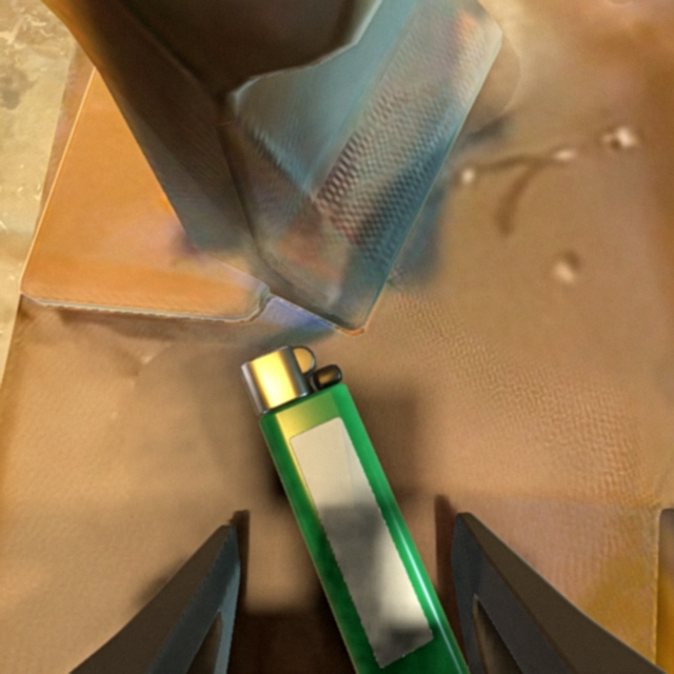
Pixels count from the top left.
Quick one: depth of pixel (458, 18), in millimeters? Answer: Roughly 123 millimeters from the viewpoint.
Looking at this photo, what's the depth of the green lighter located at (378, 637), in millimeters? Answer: Depth: 94 millimeters.
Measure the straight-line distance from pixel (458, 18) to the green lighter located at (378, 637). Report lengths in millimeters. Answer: Somewhere around 153 millimeters.
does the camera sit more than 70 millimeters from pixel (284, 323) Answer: yes
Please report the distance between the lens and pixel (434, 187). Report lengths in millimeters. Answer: About 132 millimeters from the camera.
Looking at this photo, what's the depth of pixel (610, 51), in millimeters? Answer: Pixel (610, 51) sits about 152 millimeters away.
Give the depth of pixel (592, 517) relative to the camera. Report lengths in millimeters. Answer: 117 millimeters, roughly.
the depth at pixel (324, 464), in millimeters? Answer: Around 100 millimeters.
